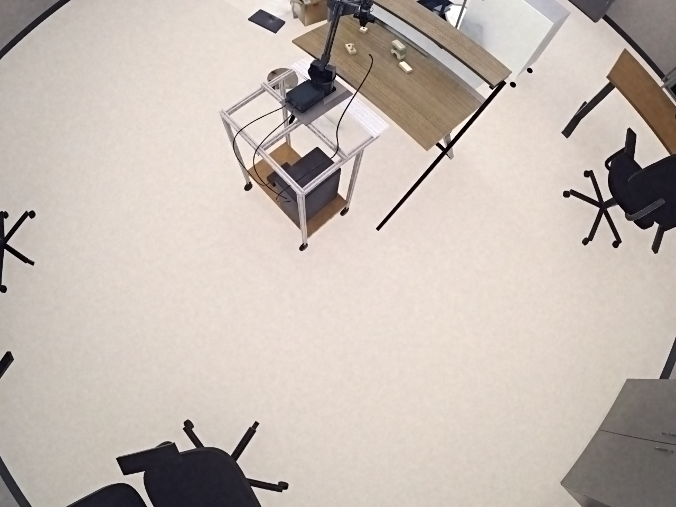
Operator: What's the range from the camera to the spot at 649,183 (feet)? A rough figure will do.
Robot: 4
Operator: The spot at 486,56 is less than 9 feet from camera, true?
Robot: Yes.
Operator: What's the 3D distance the spot at 402,96 to the spot at 354,53 (feet)? A rough figure will do.
Robot: 1
Operator: Camera-to-spot at 354,53 range (feet)? A rough figure will do.
Robot: 4
Operator: How far is the spot at 303,224 from me, looking through this camera (feet)? A rough figure will do.
Robot: 5
Operator: What depth would a depth sensor at the camera report for the spot at 402,96 (feet)? A rough figure will do.
Robot: 4
Operator: need distance the spot at 486,56 to the spot at 303,224
Answer in feet. A rough figure will do.
Robot: 4
